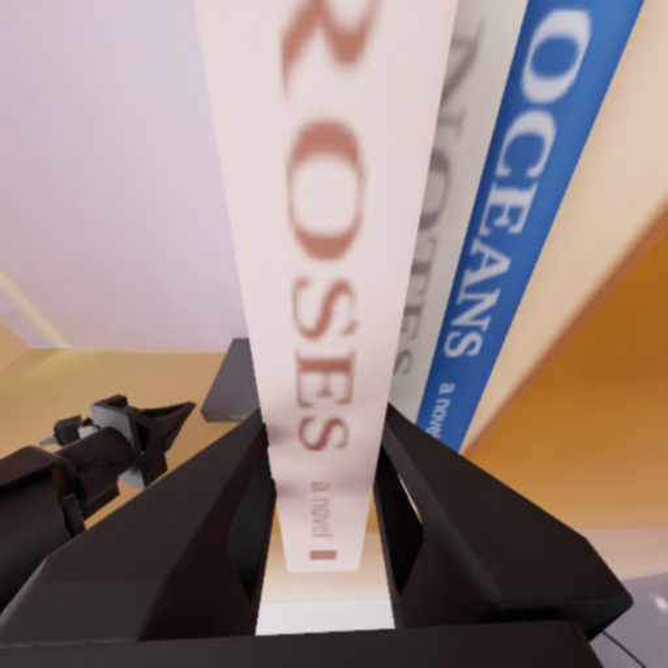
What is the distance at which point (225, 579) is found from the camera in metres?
0.046

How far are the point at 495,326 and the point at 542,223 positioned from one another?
0.044m

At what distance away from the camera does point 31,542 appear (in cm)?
16.4

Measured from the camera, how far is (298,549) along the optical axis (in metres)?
0.109

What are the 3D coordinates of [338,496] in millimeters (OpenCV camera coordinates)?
(2, 61, 90)

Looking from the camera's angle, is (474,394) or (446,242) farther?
(474,394)

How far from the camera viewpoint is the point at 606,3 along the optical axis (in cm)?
6.5

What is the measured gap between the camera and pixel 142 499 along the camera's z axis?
1.67 inches

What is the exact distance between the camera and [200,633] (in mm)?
38

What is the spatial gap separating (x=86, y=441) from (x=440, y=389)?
0.343 m

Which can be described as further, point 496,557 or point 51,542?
point 51,542

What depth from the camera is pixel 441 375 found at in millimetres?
124

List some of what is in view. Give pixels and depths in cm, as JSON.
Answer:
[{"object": "pink book", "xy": [342, 258], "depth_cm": 4.9}]

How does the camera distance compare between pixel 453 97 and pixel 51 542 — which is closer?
pixel 453 97

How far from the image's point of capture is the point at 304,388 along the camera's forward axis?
0.064 metres

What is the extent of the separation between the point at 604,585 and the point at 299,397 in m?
0.058

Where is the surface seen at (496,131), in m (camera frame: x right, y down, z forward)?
(0.053, -0.066, 0.078)

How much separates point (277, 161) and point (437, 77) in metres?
0.028
